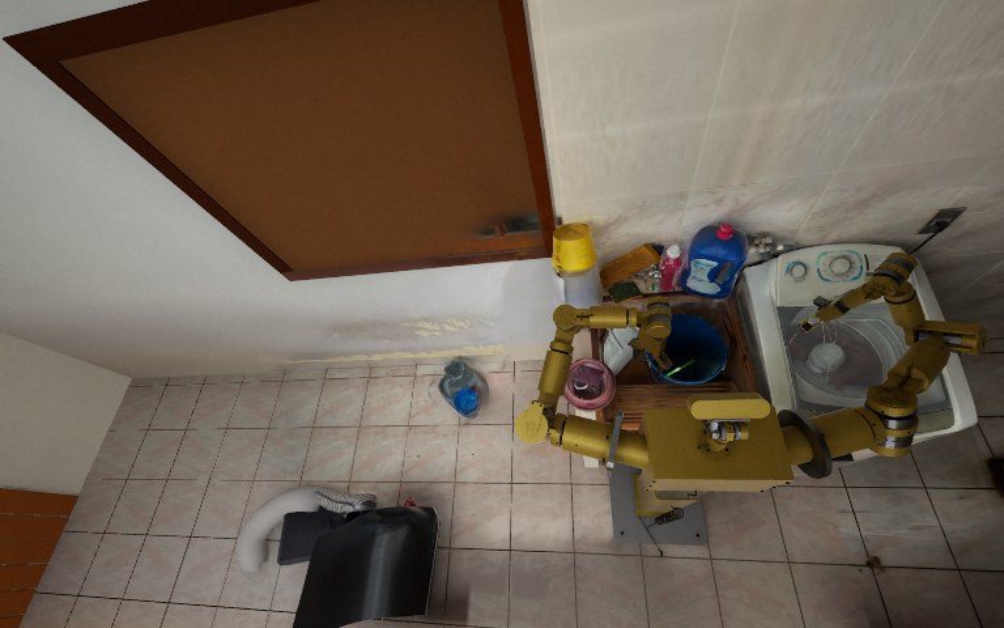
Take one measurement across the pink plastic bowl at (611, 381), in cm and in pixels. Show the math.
Real span ≈ 19.6 cm
Edges: (584, 412), (597, 360)
Apparent span = √((597 - 584)² + (412 - 360)²) = 54 px
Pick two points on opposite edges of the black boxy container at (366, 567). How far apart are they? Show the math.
Real span ≈ 51.7 cm
Edges: (366, 510), (366, 619)
Apparent span = 619 - 510 = 109 px
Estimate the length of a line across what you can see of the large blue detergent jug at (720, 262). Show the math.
Real span ≈ 19.2 cm
Edges: (687, 252), (739, 269)
Apparent span = √((739 - 687)² + (269 - 252)²) = 55 px
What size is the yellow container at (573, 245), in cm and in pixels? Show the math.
Real span ≈ 17.7 cm
Edges: (569, 223), (576, 270)
Apparent span = √((576 - 569)² + (270 - 223)²) = 48 px
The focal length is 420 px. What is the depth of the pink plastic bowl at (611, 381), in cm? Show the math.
Distance from the camera = focal length × real span / apparent span = 420 × 19.6 / 54 = 152.4 cm
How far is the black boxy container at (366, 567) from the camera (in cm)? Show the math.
Distance from the camera = focal length × real span / apparent span = 420 × 51.7 / 109 = 199.2 cm
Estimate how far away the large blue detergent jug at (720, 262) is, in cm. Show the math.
Distance from the camera = focal length × real span / apparent span = 420 × 19.2 / 55 = 146.6 cm
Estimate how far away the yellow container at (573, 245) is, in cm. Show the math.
Distance from the camera = focal length × real span / apparent span = 420 × 17.7 / 48 = 154.9 cm
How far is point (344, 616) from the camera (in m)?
1.89
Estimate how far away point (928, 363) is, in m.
1.07
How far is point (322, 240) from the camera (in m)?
1.67
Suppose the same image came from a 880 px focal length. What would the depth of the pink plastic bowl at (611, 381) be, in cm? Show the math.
Distance from the camera = focal length × real span / apparent span = 880 × 19.6 / 54 = 319.4 cm
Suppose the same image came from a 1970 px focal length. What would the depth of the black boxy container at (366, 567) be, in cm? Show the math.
Distance from the camera = focal length × real span / apparent span = 1970 × 51.7 / 109 = 934.4 cm
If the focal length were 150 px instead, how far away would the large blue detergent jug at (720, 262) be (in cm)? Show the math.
Distance from the camera = focal length × real span / apparent span = 150 × 19.2 / 55 = 52.4 cm
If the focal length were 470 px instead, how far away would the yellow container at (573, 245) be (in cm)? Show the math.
Distance from the camera = focal length × real span / apparent span = 470 × 17.7 / 48 = 173.3 cm
